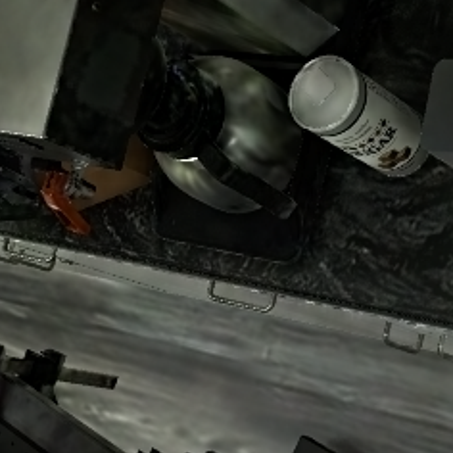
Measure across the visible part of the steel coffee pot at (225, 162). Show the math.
Actual size ≈ 15.8 cm
Edge pixels: (203, 201), (257, 71)
Size in pixels = √((257 - 203)² + (201 - 71)²) = 141 px
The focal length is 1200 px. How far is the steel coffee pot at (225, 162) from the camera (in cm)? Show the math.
Depth = focal length × actual size / size in pixels = 1200 × 15.8 / 141 = 134.5 cm
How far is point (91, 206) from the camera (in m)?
1.575
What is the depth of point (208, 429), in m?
2.477
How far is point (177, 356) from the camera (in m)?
2.554
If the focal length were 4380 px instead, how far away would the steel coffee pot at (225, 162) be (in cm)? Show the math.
Depth = focal length × actual size / size in pixels = 4380 × 15.8 / 141 = 490.8 cm
